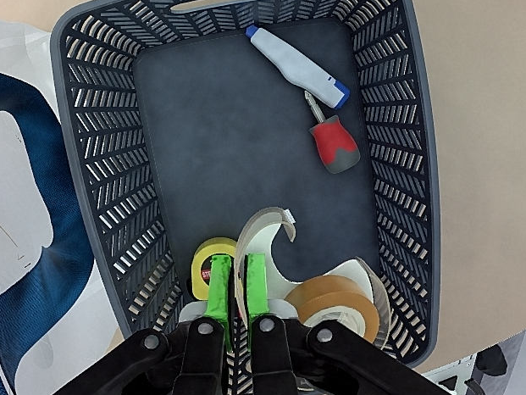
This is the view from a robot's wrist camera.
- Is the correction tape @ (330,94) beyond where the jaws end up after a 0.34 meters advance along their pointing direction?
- No
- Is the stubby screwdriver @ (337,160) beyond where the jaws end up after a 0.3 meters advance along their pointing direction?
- No
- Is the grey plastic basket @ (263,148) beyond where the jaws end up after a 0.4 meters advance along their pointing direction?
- No
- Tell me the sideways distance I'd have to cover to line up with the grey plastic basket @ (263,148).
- Maybe 0.8 inches right.
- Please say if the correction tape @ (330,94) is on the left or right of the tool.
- Confirmed: right.
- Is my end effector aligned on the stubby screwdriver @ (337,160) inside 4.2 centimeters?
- No
